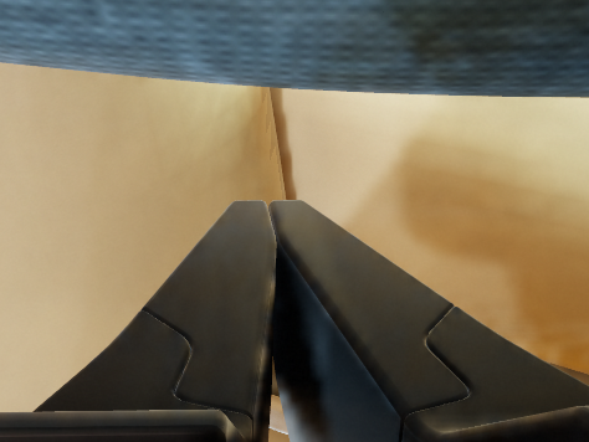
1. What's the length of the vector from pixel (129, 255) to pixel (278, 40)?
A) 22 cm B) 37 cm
A
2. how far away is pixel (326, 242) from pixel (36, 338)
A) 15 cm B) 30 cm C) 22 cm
C
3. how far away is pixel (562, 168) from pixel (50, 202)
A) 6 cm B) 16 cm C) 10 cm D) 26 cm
B
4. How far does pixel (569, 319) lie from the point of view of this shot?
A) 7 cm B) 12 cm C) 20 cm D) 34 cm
D
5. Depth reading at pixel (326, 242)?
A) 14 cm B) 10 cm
B
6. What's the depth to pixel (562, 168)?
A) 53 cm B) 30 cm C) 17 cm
B
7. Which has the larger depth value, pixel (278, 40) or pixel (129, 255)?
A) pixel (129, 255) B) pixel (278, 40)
A
